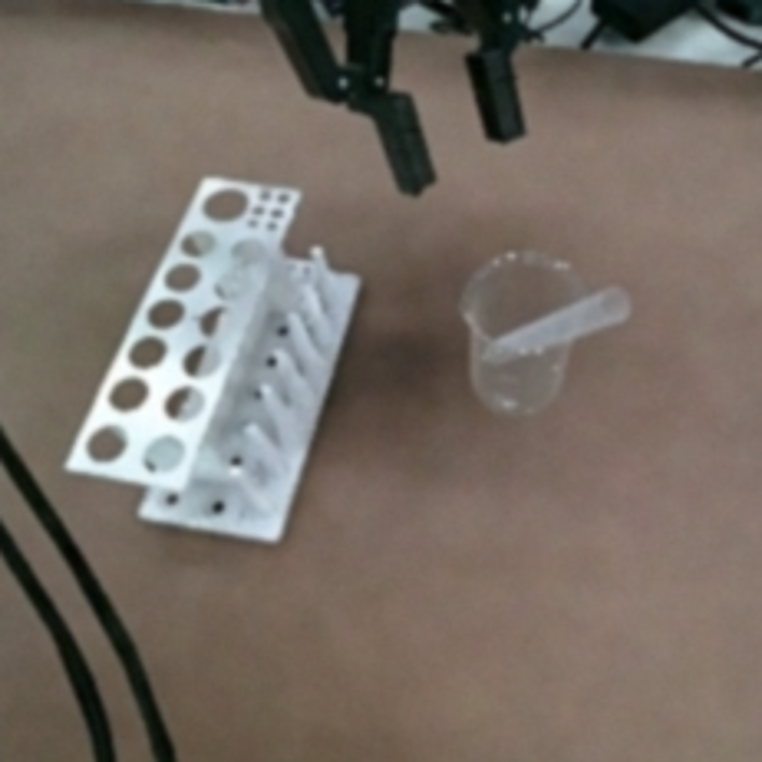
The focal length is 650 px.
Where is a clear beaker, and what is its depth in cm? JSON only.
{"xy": [493, 288], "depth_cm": 44.1}
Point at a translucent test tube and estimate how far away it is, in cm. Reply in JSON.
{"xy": [608, 305], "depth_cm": 35.1}
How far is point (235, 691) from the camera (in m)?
0.41
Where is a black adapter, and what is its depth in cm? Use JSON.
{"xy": [747, 1], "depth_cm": 65.3}
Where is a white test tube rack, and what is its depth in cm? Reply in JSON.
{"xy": [285, 437], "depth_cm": 46.6}
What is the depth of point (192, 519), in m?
0.45
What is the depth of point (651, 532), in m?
0.45
